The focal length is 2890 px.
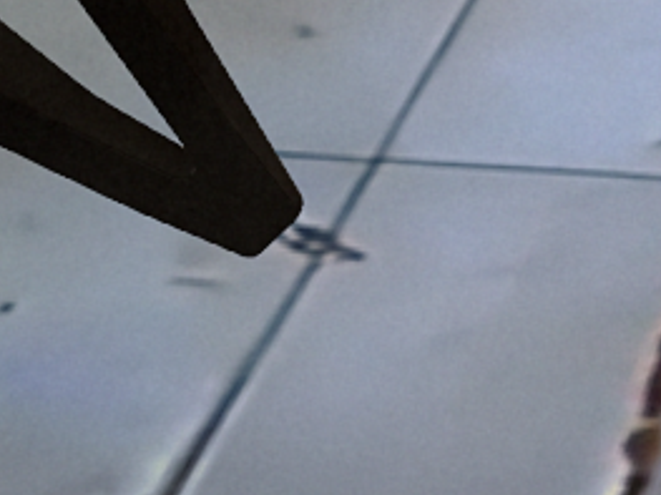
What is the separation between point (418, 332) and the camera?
3.805 feet

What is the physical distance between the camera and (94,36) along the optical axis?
1426mm

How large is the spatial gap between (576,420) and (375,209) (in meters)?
0.191

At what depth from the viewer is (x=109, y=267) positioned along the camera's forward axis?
1230 millimetres

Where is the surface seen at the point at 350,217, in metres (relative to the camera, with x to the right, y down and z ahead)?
(0.009, -0.013, 1.246)

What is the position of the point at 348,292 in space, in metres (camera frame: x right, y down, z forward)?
(0.007, 0.019, 1.192)

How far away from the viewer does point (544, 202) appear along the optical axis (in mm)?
1241

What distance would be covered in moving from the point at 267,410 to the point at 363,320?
0.071 metres

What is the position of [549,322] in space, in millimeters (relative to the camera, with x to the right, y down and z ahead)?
(88, 30, 1156)

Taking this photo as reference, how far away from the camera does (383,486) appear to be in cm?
107.0

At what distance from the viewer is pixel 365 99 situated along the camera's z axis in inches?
52.74

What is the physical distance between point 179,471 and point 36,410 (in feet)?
0.254

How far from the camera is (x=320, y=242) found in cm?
123.0

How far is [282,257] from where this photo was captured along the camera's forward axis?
122.2 centimetres

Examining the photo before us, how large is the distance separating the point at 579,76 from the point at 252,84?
15.4 centimetres

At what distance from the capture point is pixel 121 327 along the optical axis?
1186 millimetres

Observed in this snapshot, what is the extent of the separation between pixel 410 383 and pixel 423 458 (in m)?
0.053

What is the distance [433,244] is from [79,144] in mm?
820
